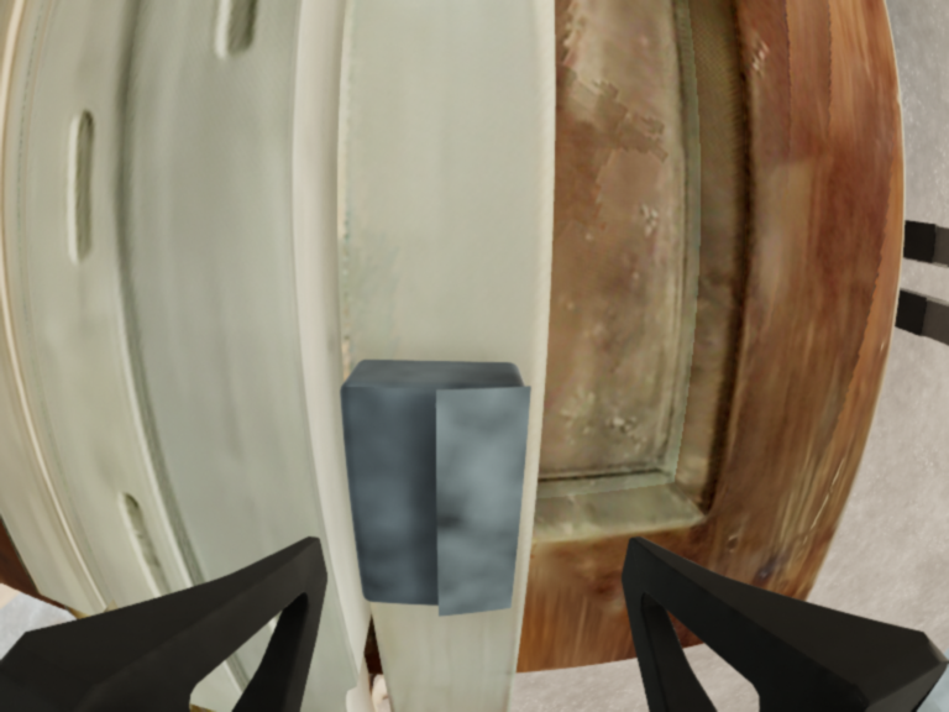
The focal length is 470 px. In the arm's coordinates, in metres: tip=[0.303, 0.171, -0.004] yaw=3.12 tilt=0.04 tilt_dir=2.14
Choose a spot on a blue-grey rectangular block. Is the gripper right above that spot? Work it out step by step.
Blue-grey rectangular block: pixel (403, 436)
Going straight down, the gripper lands at: (472, 506)
Error right in the image ≈ -0.019 m
Error up in the image ≈ 0.021 m
Image right, in the arm's axes = (cos(yaw), sin(yaw)) = (cos(3.12), sin(3.12)) = (-1.000, 0.022)
Image up, in the arm's axes = (-sin(yaw), cos(yaw)) = (-0.022, -1.000)
Move = error right × image right + error up × image up = -0.019 × (-1.000, 0.022) + 0.021 × (-0.022, -1.000) = (0.019, -0.021) m
Goal = tip + move = (0.303, 0.171) + (0.019, -0.021) = (0.322, 0.150) m
Length of the move = √(0.019² + (-0.021)²) = 0.028 m
Lined up (within 0.02 m)? 0.028 ≥ 0.02, so no
